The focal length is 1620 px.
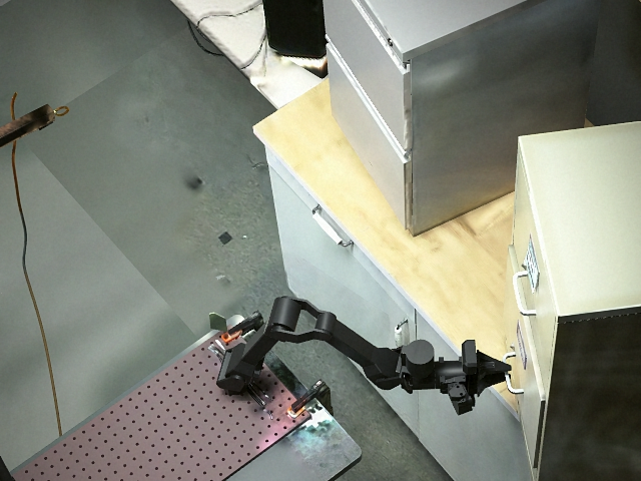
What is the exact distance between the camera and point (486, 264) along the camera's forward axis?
3.698 m

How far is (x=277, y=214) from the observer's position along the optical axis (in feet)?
14.001

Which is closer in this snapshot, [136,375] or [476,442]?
[476,442]

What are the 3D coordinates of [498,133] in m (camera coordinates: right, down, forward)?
(0.392, -0.235, 3.569)

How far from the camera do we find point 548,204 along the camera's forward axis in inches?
112.35

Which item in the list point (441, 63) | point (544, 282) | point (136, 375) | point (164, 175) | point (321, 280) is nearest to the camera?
point (544, 282)

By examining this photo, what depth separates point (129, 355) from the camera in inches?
182.75

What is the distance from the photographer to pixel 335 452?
3.444 metres

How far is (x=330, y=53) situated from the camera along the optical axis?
3.676m

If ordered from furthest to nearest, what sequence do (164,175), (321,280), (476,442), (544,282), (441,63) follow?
1. (164,175)
2. (321,280)
3. (476,442)
4. (441,63)
5. (544,282)

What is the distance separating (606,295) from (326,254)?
1.431m

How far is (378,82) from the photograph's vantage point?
3.419 metres

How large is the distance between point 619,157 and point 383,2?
0.631 metres

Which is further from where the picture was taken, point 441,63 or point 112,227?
point 112,227

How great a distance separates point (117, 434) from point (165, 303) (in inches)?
50.03

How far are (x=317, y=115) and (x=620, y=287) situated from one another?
136.3 centimetres

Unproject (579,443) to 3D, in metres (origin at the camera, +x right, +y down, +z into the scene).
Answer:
(0.507, 0.397, 3.165)

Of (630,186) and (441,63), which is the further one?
(441,63)

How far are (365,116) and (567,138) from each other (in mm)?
780

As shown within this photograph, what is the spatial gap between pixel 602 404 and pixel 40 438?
199.5 centimetres

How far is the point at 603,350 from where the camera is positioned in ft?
9.355

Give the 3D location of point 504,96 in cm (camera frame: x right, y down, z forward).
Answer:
(39.4, -30.8, 346.4)

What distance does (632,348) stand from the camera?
2.857 m
